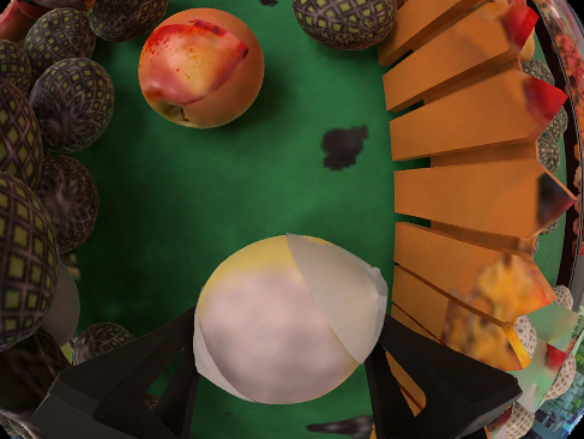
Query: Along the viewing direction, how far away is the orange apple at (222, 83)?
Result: 0.10 metres or so.
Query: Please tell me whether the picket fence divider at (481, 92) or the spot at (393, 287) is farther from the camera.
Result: My answer is the spot at (393, 287).
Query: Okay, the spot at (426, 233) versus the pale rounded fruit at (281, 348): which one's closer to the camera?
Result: The nearer one is the pale rounded fruit at (281, 348).
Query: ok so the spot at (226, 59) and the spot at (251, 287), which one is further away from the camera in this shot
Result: That's the spot at (226, 59).
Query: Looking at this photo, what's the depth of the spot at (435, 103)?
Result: Approximately 0.11 metres.
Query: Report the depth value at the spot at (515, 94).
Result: It's 0.06 metres away.
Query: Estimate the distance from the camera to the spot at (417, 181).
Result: About 0.14 metres from the camera.
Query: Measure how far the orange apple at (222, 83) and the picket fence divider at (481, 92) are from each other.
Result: Close to 0.13 metres.
